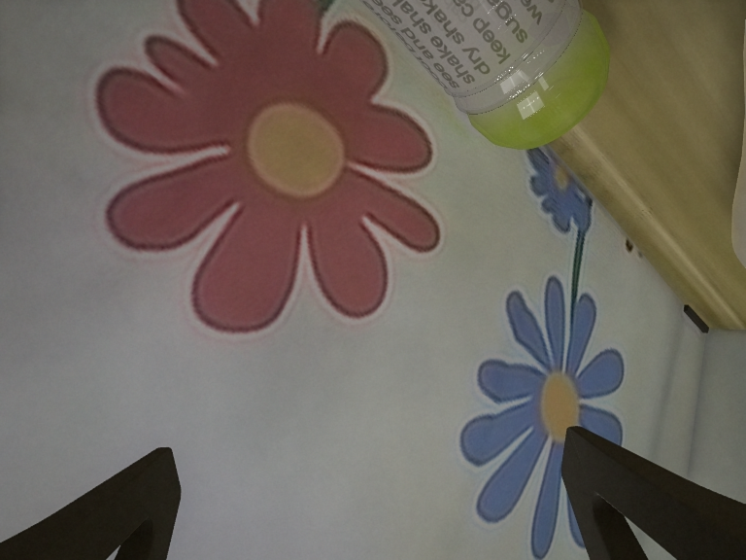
Question: Should the end effector go left or right so it's aligned with the spot at pixel (201, 119)? Return JSON.
Answer: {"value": "left"}

Question: The spot at pixel (0, 441) or the spot at pixel (724, 263) — which is the hand nearer to? Return JSON.
Answer: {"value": "spot at pixel (0, 441)"}

Question: For this image, determine the depth of the spot at pixel (201, 119). Give it in m. Return JSON.
Answer: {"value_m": 0.186}

Question: What up/down adjustment of the end effector, in its own frame, centers it on the spot at pixel (201, 119) in m? Return JSON. Count up as positive.
Answer: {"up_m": 0.067}

